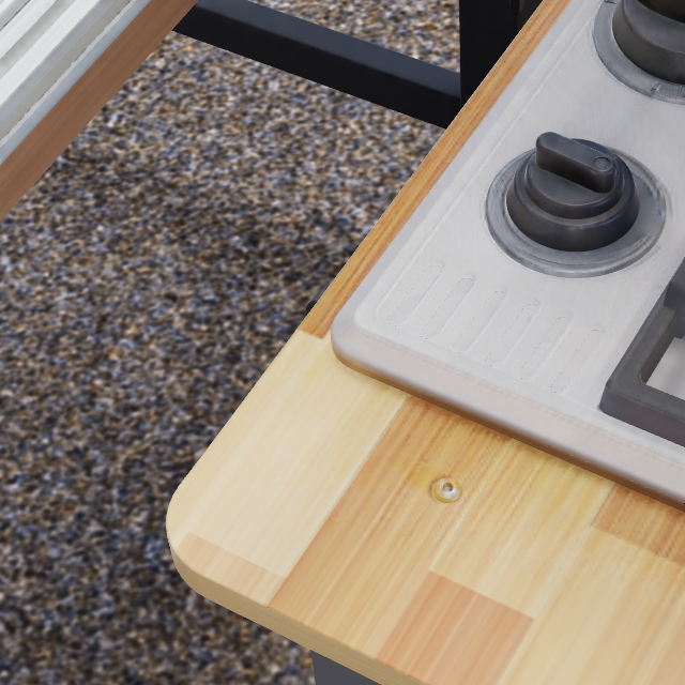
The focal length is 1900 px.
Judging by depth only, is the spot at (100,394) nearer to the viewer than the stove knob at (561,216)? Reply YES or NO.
NO
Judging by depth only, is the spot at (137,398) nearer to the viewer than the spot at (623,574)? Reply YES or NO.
NO
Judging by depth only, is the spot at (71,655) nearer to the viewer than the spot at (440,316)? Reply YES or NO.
NO
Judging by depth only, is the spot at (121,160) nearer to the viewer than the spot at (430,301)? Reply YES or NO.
NO
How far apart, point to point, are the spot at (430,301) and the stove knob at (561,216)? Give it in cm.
4.1
